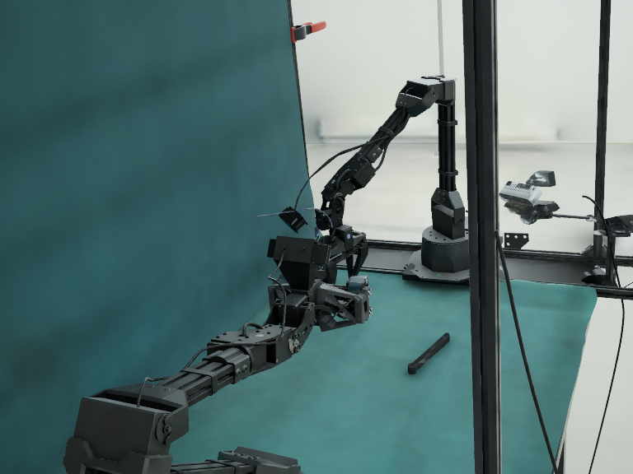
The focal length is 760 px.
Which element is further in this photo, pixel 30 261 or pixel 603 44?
pixel 603 44

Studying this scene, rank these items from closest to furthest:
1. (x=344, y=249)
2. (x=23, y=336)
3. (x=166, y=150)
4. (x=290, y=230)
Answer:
(x=23, y=336) < (x=166, y=150) < (x=344, y=249) < (x=290, y=230)

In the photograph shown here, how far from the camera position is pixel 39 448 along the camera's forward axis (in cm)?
114.0

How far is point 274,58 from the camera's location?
5.919 feet

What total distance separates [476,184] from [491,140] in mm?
38

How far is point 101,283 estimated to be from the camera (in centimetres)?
126.8

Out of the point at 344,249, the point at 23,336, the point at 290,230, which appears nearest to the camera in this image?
the point at 23,336

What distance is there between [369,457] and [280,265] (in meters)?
0.394

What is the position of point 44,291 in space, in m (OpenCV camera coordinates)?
(-0.415, 0.084, 1.154)

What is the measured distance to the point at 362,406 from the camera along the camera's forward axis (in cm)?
133.9

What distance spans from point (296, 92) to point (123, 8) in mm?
690

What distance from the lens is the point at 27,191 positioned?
111.5 cm

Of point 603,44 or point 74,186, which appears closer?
point 74,186

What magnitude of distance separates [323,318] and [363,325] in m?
0.568

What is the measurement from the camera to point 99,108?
4.088 feet

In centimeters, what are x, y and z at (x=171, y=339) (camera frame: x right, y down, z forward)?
(-27.8, 19.8, 145.4)

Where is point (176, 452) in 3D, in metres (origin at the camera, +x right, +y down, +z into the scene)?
(-0.235, 0.362, 1.269)

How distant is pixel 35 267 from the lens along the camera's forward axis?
113.4 cm

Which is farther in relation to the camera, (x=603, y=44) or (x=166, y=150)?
(x=603, y=44)

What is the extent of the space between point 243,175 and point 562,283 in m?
0.747

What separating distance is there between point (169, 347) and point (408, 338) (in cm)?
48.0

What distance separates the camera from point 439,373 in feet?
4.643

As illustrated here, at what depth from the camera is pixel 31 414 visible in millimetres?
1129
